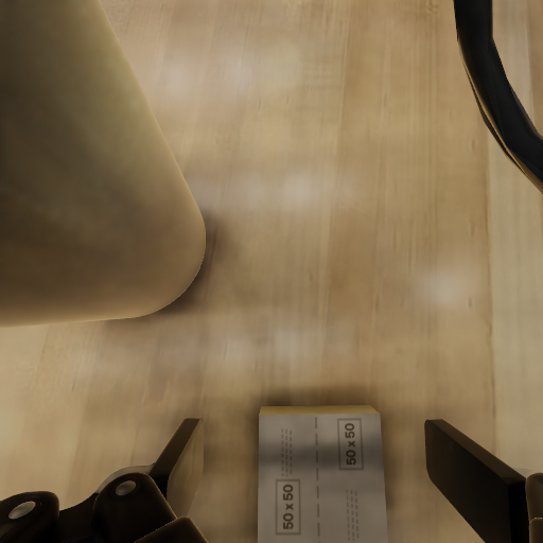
Prompt: The spot at (223, 108), relative to the gripper: left side or right side? Reply in plain English.
Response: Left for the spot at (223, 108).

Prompt: how far forward along the gripper's axis is the spot at (223, 108) relative to the finger tips
A rough figure will do. Reply in plain English.
Response: About 2 cm along the axis.

Prompt: Given the gripper's current pointing direction, how far ahead of the fingertips is the spot at (320, 279)? A rough figure will do. Reply in plain English.
Response: 1 cm or so.

Prompt: Looking at the gripper, is the spot at (269, 360) off to its left or its right? Reply in plain English.
Response: That's left.

Prompt: what's the in-plane offset to the spot at (320, 279) from the tool tip's line
A rough figure will do. Reply in plain English.
Response: 1 cm right and 6 cm up should do it.

